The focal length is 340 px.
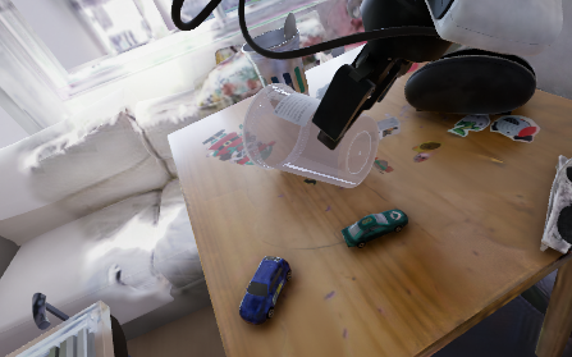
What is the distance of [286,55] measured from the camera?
0.673 feet

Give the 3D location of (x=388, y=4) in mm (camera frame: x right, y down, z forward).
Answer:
(67, -113, 223)

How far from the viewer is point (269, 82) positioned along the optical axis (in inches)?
22.30

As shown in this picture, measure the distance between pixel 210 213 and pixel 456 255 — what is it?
313 millimetres

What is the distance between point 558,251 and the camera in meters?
0.262

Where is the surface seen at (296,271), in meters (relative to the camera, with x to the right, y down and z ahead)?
(0.011, 0.097, 0.341)

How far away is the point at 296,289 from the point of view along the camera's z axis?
1.065ft

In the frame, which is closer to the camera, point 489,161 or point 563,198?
point 563,198

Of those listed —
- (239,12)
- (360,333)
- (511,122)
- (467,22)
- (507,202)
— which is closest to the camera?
(467,22)

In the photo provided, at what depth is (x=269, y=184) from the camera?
47.3 cm

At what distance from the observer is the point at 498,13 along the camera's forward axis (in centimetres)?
15.4

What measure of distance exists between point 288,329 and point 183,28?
0.809 ft

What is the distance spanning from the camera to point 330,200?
408mm

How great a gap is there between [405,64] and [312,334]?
0.810 ft

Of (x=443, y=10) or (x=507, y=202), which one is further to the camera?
(x=507, y=202)

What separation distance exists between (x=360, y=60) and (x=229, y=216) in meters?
0.269

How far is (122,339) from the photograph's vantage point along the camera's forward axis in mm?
764
